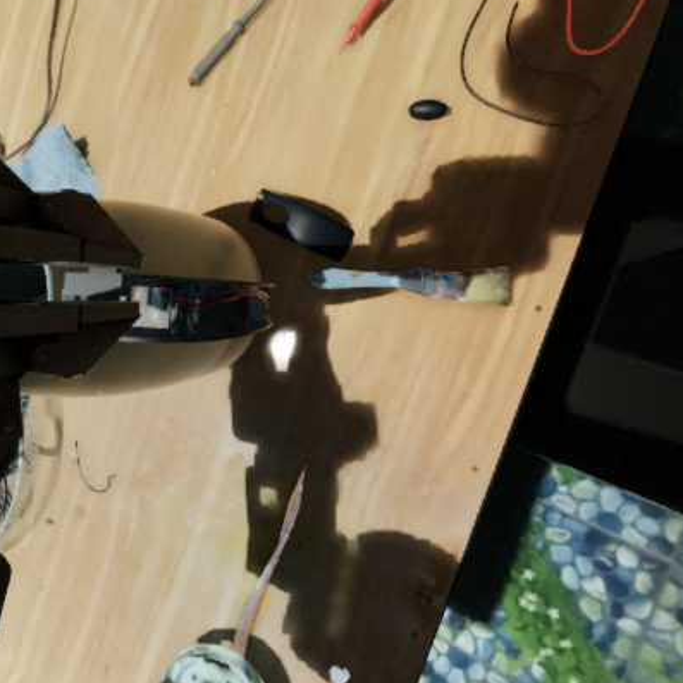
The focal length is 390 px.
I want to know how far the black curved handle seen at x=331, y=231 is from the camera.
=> 312 mm
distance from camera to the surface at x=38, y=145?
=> 373 mm
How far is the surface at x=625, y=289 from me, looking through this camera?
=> 647 mm
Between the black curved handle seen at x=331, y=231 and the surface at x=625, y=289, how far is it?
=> 545 mm
